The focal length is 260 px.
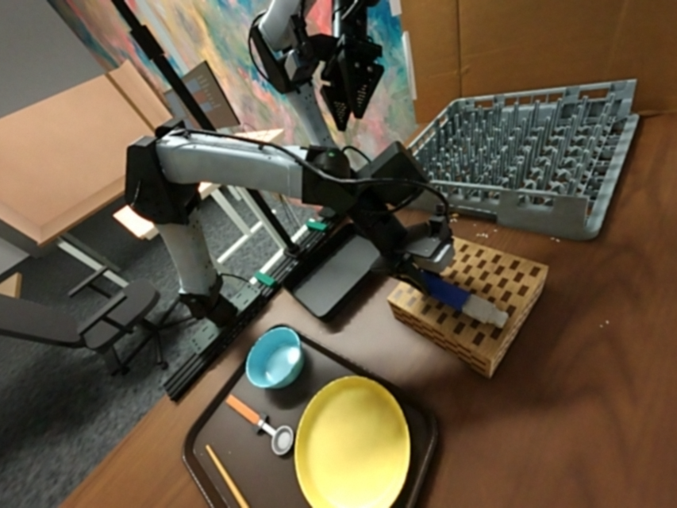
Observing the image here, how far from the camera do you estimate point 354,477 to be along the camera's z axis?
1.229 ft

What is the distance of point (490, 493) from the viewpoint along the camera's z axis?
0.319 m

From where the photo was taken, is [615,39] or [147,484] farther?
[615,39]

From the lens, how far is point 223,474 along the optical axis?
44.2 cm

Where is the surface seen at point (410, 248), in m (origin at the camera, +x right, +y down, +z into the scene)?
(0.100, -0.008, 0.345)

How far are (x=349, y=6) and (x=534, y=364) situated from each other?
0.610 metres

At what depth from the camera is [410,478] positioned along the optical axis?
35.4 cm

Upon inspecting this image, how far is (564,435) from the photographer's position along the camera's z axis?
0.328m

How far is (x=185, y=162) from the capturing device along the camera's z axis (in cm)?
33.1

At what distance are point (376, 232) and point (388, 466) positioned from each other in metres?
0.340

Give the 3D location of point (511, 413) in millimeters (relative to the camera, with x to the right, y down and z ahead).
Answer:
(252, 229, 363)

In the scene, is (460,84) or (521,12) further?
(460,84)

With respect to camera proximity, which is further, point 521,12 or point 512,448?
point 521,12

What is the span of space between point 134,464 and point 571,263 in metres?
0.944

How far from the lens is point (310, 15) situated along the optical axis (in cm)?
111.0

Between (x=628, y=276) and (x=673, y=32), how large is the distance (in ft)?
2.024

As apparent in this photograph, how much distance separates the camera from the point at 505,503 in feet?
1.013
